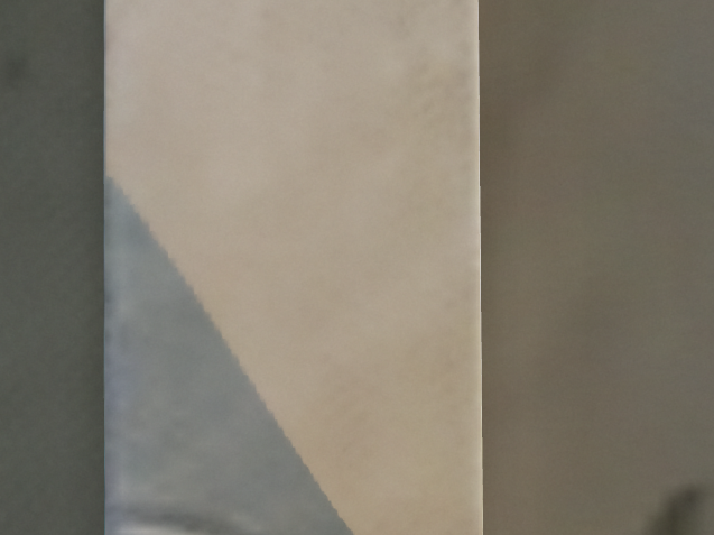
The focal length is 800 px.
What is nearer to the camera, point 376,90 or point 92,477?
point 376,90

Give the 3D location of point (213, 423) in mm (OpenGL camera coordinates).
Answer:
(-15, -16, -83)

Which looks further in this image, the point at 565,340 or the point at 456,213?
the point at 565,340

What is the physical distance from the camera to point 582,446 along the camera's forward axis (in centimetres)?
14.6

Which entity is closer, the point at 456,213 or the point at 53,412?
the point at 456,213

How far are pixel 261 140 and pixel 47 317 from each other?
0.249 ft

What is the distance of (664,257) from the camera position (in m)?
0.147

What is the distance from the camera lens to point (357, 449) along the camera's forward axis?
0.084 meters

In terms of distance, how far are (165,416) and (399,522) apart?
0.027 m

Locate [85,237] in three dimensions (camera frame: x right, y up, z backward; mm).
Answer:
(-48, 5, -141)

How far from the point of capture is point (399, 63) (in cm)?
8.6

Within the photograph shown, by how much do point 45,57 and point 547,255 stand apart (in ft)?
0.316

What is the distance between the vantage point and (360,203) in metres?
0.085

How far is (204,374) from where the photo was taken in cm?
8.3

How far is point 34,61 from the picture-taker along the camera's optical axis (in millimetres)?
141

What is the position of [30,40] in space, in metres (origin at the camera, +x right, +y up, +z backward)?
(-0.058, 0.040, -0.141)

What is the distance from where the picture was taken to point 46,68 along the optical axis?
0.462ft

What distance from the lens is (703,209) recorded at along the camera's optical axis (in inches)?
5.79

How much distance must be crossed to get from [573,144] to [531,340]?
0.036 metres

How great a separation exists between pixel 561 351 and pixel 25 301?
97mm

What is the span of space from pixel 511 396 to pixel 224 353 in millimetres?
76
